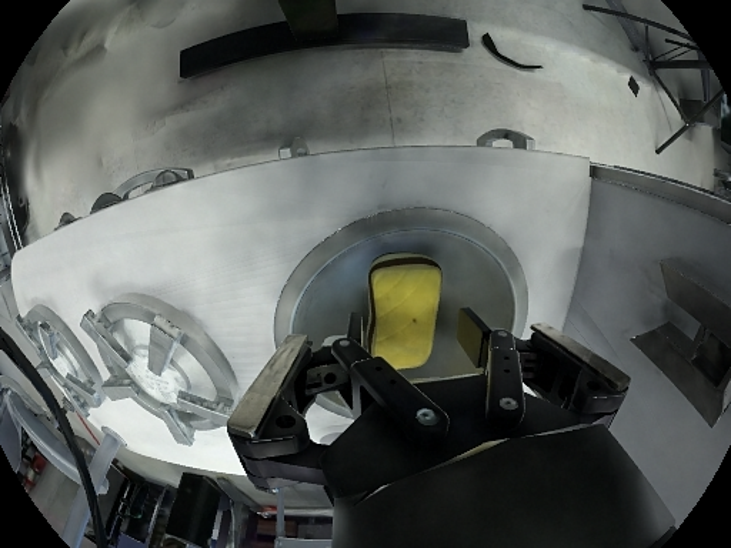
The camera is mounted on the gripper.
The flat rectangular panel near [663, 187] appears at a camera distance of 7.5 cm.
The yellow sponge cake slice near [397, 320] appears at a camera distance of 17.5 cm.
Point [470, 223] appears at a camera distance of 13.5 cm.
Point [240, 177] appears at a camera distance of 12.0 cm.
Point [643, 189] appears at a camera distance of 8.9 cm.
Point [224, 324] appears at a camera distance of 15.3 cm.
